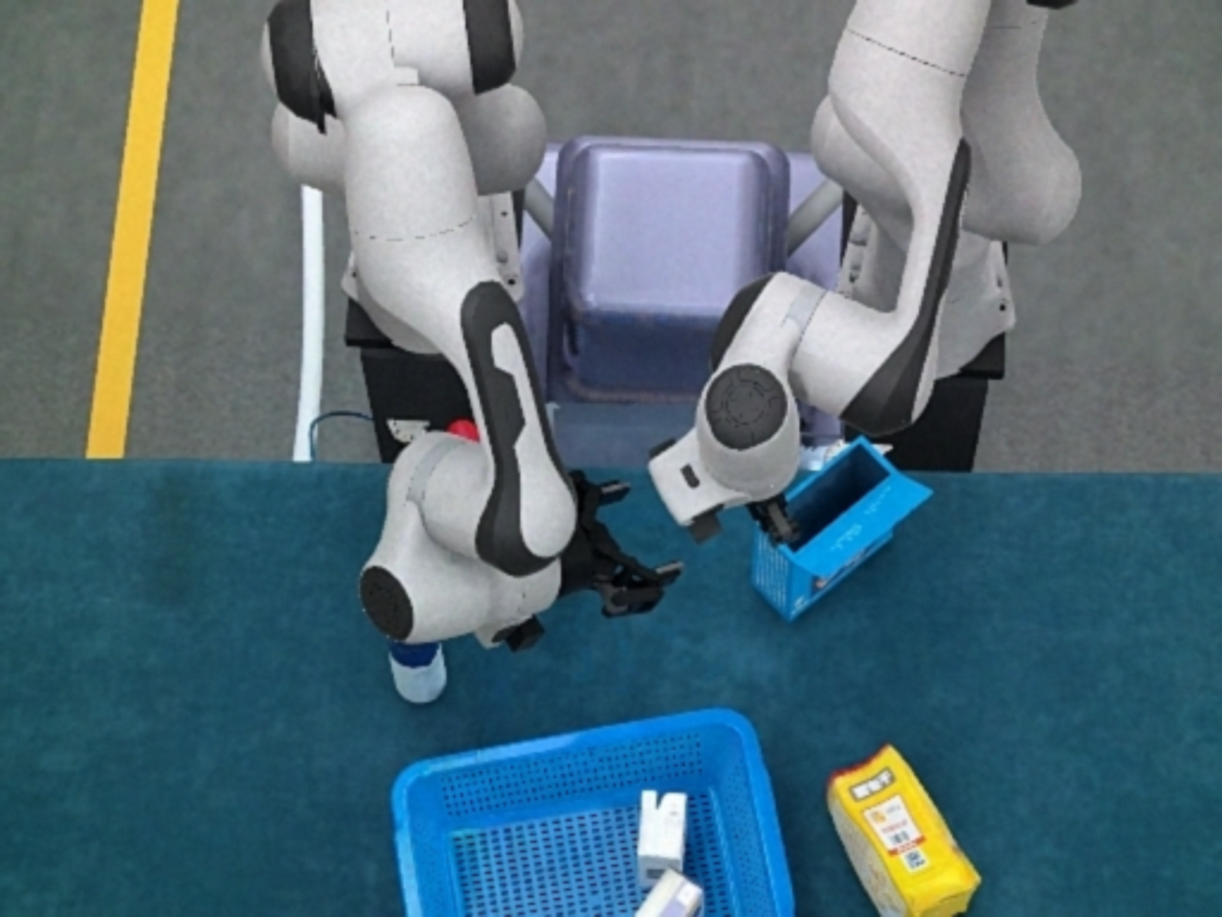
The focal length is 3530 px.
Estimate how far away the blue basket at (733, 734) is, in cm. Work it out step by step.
Physical size ≈ 35.9 cm
Opposite edges: (391, 811), (775, 811)
Apparent size = 775 - 391 = 384 px
Depth = focal length · physical size / apparent size = 3530 · 35.9 / 384 = 330.0 cm
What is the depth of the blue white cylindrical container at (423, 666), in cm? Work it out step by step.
Physical size ≈ 4.9 cm
Opposite edges: (393, 672), (443, 663)
Apparent size = √((443 - 393)² + (672 - 663)²) = 51 px
Depth = focal length · physical size / apparent size = 3530 · 4.9 / 51 = 339.2 cm
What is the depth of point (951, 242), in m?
2.954
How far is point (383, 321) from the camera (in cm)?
357.9
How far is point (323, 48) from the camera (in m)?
2.935
